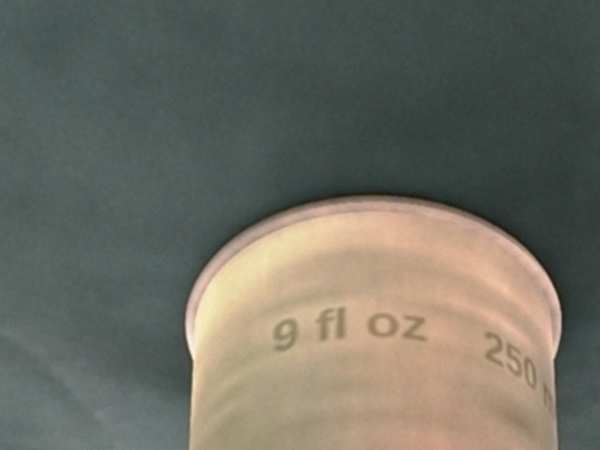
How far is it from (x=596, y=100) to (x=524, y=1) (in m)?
0.02

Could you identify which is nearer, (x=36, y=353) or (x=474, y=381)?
(x=474, y=381)

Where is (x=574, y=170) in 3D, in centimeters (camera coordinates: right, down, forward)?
(4.7, -0.9, 14.0)

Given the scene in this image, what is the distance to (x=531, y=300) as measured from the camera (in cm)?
14.8

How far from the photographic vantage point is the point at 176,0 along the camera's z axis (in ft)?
0.41

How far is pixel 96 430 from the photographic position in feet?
0.65

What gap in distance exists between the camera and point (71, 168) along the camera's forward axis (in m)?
0.15

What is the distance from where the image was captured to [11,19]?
12.9cm

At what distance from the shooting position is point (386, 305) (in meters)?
0.13

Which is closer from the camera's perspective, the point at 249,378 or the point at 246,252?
the point at 249,378

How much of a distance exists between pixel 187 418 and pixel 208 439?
0.202ft

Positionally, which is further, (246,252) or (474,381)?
(246,252)

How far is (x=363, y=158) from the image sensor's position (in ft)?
0.46

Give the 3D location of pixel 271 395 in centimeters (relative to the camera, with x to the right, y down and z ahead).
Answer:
(-0.4, 2.6, 12.6)

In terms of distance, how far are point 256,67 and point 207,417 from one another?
0.184 feet

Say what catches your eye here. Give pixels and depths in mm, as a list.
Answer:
- white cup [379, 351]: 126 mm

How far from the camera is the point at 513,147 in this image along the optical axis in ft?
0.45

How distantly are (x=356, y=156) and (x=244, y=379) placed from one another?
0.135 ft
